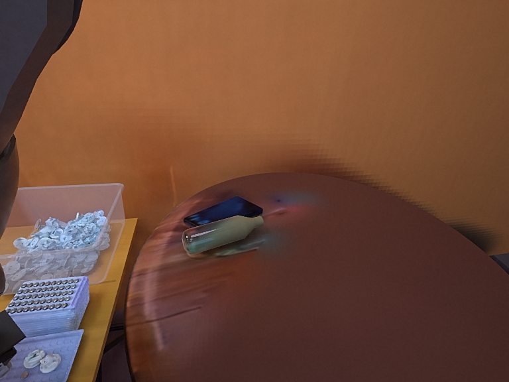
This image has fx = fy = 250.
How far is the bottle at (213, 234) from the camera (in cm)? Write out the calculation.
Real span: about 17.1 cm
Opposite edges: (183, 244), (262, 218)
Apparent span = sqrt((262 - 183)^2 + (244 - 218)^2) = 83 px
Distance from the camera = focal length * real span / apparent span = 250 * 17.1 / 83 = 51.5 cm
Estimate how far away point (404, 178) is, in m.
1.09
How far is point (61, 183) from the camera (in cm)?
79.1
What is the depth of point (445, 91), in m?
0.91
